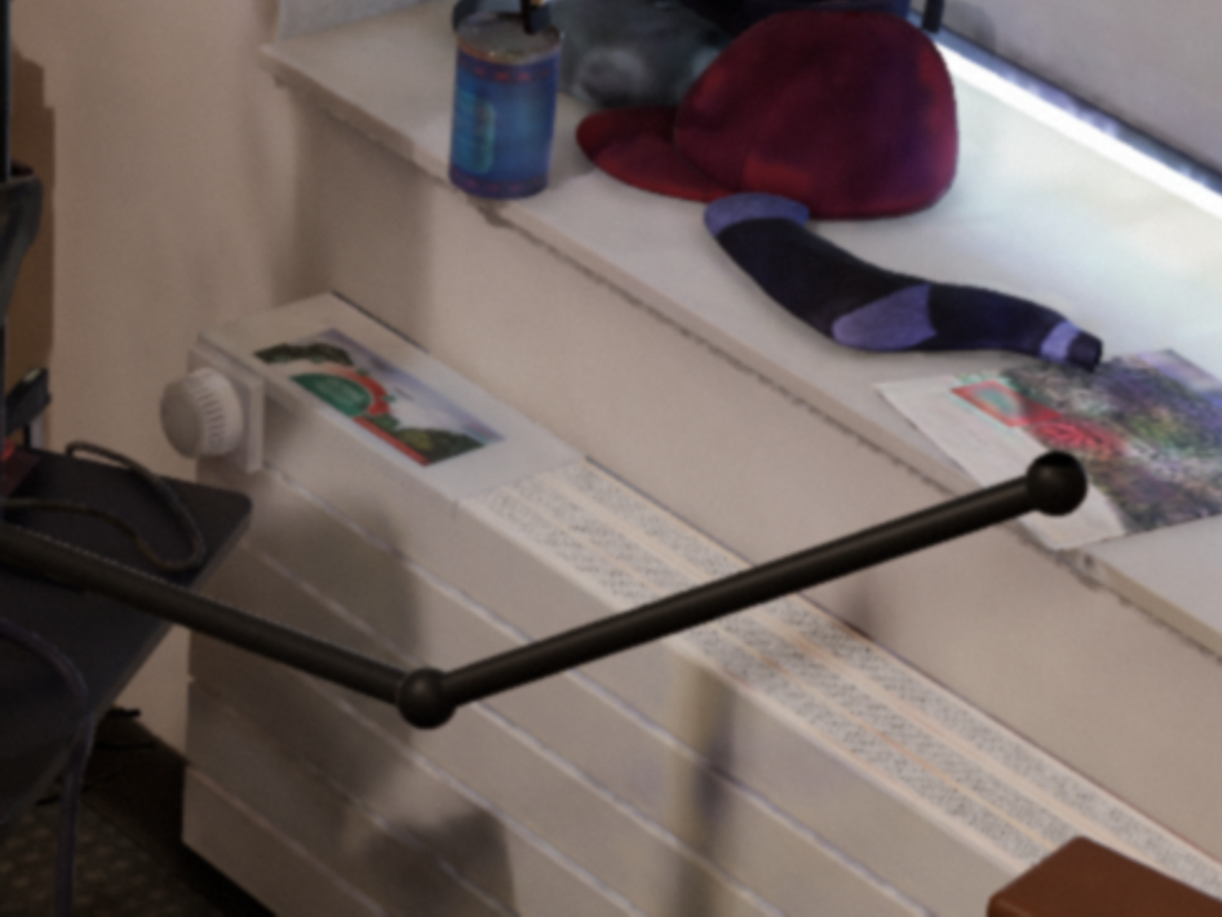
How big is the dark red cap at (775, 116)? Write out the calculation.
Physical size ≈ 27.5 cm
Edge pixels: (585, 116), (959, 116)
Size in pixels = 959 − 585 = 374 px
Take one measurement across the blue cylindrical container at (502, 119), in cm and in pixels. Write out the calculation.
Physical size ≈ 7.3 cm
Edge pixels: (450, 128), (553, 136)
Size in pixels = √((553 − 450)² + (136 − 128)²) = 103 px
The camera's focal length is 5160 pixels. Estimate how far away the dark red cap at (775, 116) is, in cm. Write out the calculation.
Depth = focal length × physical size / size in pixels = 5160 × 27.5 / 374 = 379.4 cm
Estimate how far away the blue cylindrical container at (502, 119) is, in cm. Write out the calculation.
Depth = focal length × physical size / size in pixels = 5160 × 7.3 / 103 = 365.7 cm
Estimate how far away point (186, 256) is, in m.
4.036
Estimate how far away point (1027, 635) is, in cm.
338.8
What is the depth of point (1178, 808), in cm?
331.8
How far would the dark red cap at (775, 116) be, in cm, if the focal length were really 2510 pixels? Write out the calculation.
Depth = focal length × physical size / size in pixels = 2510 × 27.5 / 374 = 184.6 cm
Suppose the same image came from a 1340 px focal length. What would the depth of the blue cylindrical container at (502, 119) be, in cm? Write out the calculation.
Depth = focal length × physical size / size in pixels = 1340 × 7.3 / 103 = 95.0 cm
